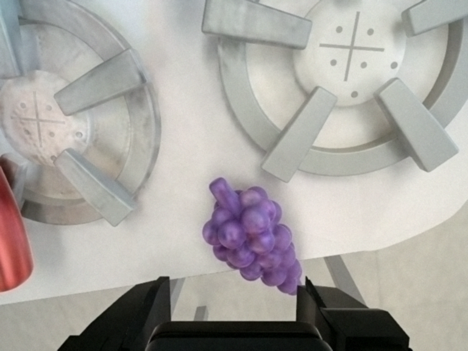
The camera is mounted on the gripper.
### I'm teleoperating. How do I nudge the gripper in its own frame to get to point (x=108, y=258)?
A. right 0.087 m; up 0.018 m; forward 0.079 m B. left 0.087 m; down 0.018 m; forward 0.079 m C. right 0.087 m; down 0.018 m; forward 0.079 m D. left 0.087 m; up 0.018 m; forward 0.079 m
B

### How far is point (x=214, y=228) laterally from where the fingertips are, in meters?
left 0.010 m

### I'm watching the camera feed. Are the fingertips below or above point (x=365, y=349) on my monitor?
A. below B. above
B

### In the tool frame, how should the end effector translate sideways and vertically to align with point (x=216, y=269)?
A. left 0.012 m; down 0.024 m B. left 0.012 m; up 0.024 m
A

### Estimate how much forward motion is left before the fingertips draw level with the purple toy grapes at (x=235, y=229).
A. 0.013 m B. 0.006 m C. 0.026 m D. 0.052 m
C

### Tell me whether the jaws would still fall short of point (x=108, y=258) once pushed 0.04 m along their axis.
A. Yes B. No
A

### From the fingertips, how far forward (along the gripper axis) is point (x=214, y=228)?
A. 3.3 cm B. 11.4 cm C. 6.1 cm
A

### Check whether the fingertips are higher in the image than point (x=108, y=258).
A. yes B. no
B

